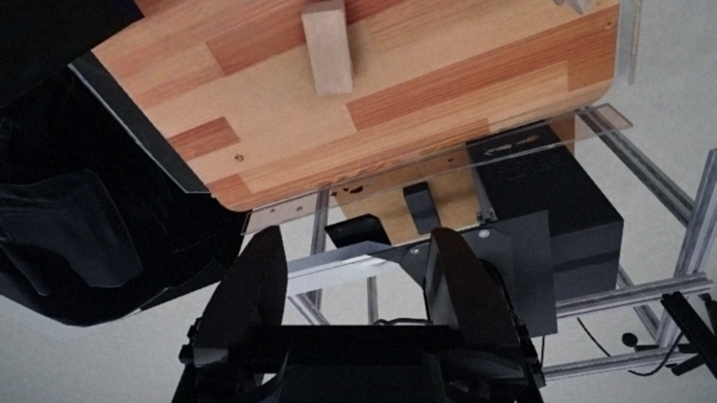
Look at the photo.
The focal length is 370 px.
nearer the camera? the spot at [263, 164] or the long plain wooden block at [330, 71]
The long plain wooden block at [330, 71]

Give me the range from the camera to the spot at [426, 61]. Spell it out.
Three hundred three millimetres

What is the depth value of the spot at [437, 355]? Spell it out.
Eighty-five millimetres

Between the spot at [337, 34] and the spot at [448, 256], which is further from where the shot was taken?
The spot at [337, 34]

Is it more than 72 millimetres from the camera to the spot at [481, 331]? True or false?
True

Please report the distance between the lens and the spot at [232, 74]. Spell it out.
Three hundred nine millimetres

How far is the spot at [481, 331] from the long plain wooden block at [330, 71]? Spell it out.
Two hundred thirty-three millimetres

